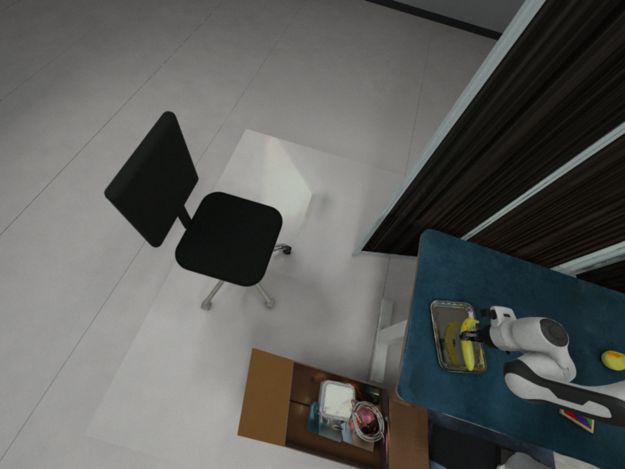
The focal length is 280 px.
(1) Camera-wise, the office chair located at (x=237, y=244) or point (x=565, y=119), which is closer?
Options: point (x=565, y=119) | the office chair located at (x=237, y=244)
Solution: point (x=565, y=119)
(2) I need to know which is nearer the camera, the yellow pear located at (x=616, y=359) or point (x=382, y=341).
Options: point (x=382, y=341) | the yellow pear located at (x=616, y=359)
Solution: the yellow pear located at (x=616, y=359)
(3) What is the distance between the camera and point (x=571, y=302)?
Options: 237.1 centimeters | 122.2 centimeters
Solution: 122.2 centimeters
(4) Depth check: is point (x=469, y=453) in front of point (x=558, y=87) from the camera's point of view?
Options: No | Yes
Solution: No
(5) Please compute the straight-line distance between the office chair located at (x=237, y=244) and the yellow pear located at (x=616, y=359).
Options: 336.5 centimeters | 37.9 centimeters | 78.5 centimeters | 162.5 centimeters
Solution: 162.5 centimeters
(6) Distance from point (x=607, y=372) to point (x=384, y=251)?
Options: 116.1 centimeters | 68.4 centimeters | 197.1 centimeters
Solution: 116.1 centimeters
(7) Tell which is farther away: point (x=384, y=251) or point (x=607, y=372).
Options: point (x=607, y=372) | point (x=384, y=251)
Solution: point (x=384, y=251)
